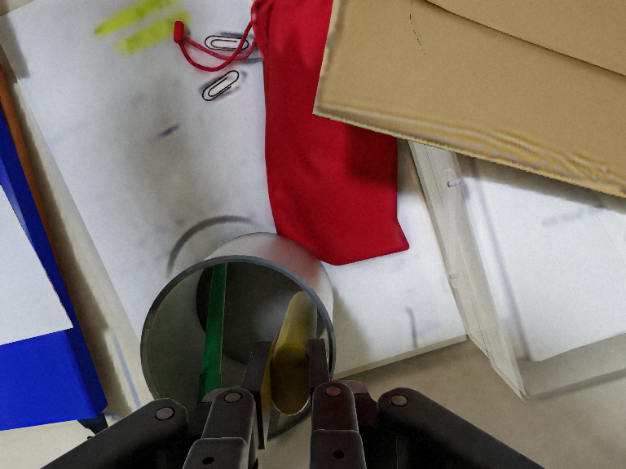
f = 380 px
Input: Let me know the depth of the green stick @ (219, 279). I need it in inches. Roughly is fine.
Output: 9 in.
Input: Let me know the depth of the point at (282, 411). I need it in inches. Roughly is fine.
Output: 6 in.
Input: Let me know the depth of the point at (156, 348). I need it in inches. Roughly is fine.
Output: 7 in.
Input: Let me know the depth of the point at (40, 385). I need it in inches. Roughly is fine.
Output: 9 in.
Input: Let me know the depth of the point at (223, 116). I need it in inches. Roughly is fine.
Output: 9 in.
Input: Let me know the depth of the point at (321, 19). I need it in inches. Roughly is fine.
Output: 7 in.
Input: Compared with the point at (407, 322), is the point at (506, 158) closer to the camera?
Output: Yes.
